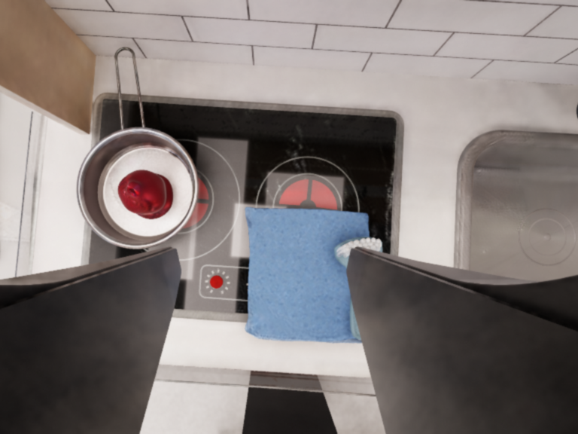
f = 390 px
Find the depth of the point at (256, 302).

It's about 33.8 centimeters away.

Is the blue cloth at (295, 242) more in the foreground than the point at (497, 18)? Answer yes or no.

No

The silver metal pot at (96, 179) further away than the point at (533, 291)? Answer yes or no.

Yes

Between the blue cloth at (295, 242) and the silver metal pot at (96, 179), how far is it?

roughly 18.1 centimeters

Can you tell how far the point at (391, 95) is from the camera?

Close to 36.4 centimeters.

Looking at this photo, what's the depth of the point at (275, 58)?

Around 34.4 centimeters.

